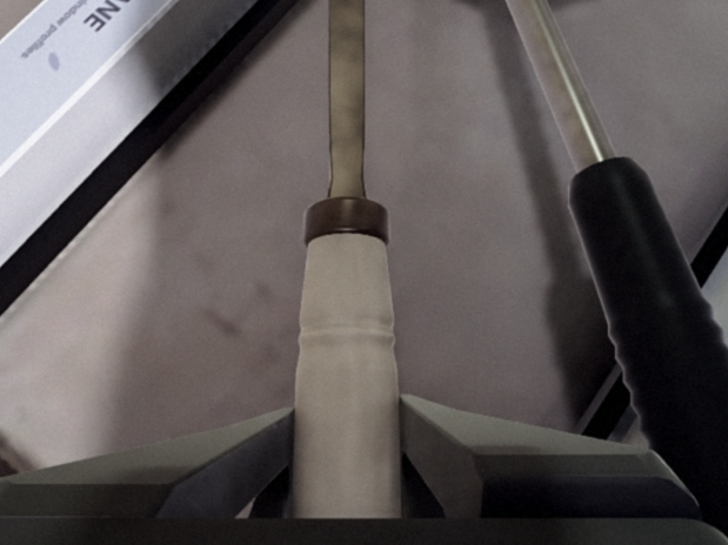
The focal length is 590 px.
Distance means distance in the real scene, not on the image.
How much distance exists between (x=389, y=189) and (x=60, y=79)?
10.8 centimetres

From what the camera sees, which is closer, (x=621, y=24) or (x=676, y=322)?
(x=676, y=322)

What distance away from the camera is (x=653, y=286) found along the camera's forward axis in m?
0.144

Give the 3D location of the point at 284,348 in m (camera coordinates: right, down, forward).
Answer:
(-0.026, 0.025, 0.190)

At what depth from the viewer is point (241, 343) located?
191 millimetres

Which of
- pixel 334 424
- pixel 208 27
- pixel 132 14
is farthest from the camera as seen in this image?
pixel 208 27

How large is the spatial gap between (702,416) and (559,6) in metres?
0.164

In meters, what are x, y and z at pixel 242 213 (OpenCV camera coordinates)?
(-0.042, -0.020, 0.203)

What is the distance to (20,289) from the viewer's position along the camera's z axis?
19.1cm

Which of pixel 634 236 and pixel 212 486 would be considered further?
pixel 634 236

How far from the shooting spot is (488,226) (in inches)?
7.95

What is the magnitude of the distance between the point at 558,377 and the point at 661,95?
0.369 feet

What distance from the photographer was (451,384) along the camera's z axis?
0.188 m

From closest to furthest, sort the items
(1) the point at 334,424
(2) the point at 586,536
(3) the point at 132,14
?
1. (2) the point at 586,536
2. (1) the point at 334,424
3. (3) the point at 132,14

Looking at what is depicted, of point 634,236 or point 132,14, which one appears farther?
point 132,14

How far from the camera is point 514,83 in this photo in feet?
0.711

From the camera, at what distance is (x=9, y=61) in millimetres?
181

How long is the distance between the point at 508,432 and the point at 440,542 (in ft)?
0.077

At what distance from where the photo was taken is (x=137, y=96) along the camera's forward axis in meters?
0.200

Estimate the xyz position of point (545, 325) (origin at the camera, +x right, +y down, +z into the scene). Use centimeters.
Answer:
(5.9, 1.8, 19.3)

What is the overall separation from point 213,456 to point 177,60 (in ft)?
0.566

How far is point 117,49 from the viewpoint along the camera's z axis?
18.2cm

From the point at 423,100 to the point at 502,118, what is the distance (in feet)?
0.096
